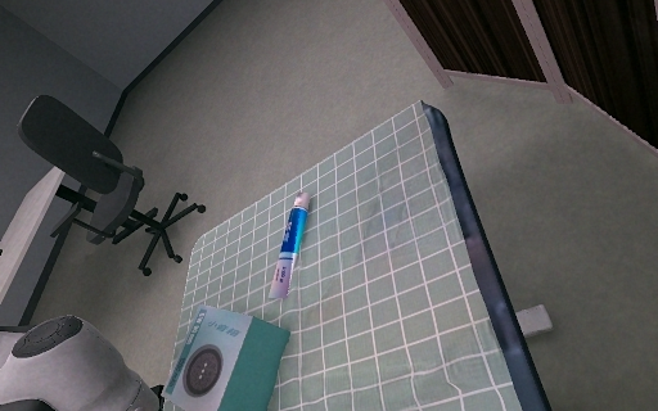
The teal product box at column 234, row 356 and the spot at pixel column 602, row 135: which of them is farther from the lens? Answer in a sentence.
Out of the teal product box at column 234, row 356 and the spot at pixel column 602, row 135, the one further from the camera is the spot at pixel column 602, row 135.
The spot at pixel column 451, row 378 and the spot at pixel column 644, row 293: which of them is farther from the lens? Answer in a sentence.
Out of the spot at pixel column 451, row 378 and the spot at pixel column 644, row 293, the one further from the camera is the spot at pixel column 644, row 293.
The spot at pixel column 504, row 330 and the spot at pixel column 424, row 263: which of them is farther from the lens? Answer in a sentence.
Out of the spot at pixel column 504, row 330 and the spot at pixel column 424, row 263, the one further from the camera is the spot at pixel column 424, row 263.
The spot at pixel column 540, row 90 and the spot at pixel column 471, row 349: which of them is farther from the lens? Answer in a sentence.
Out of the spot at pixel column 540, row 90 and the spot at pixel column 471, row 349, the one further from the camera is the spot at pixel column 540, row 90.
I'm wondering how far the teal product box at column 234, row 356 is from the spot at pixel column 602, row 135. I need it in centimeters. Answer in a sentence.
From the spot at pixel column 602, row 135 to the teal product box at column 234, row 356 it is 128.7 cm.
